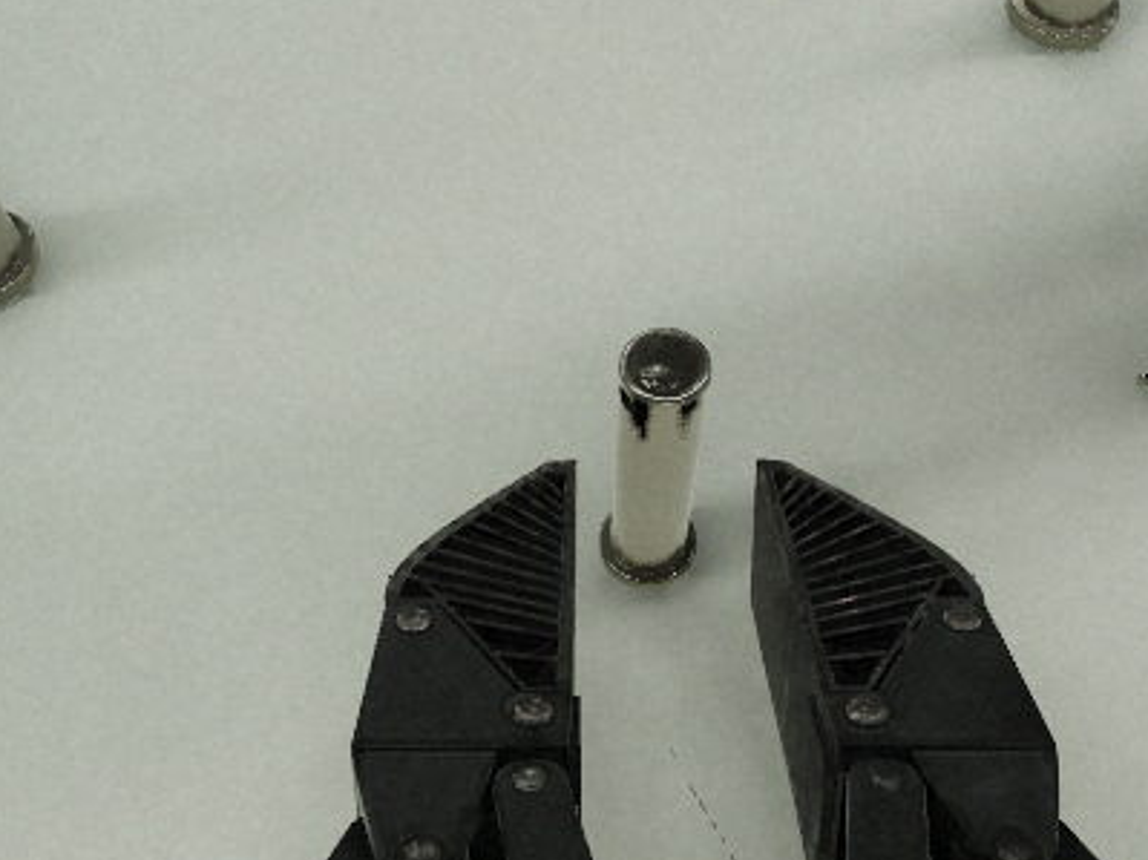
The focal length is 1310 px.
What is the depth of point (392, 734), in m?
0.14
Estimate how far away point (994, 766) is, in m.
0.14
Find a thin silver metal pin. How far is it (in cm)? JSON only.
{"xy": [648, 432], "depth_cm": 19.5}
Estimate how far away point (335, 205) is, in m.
0.29
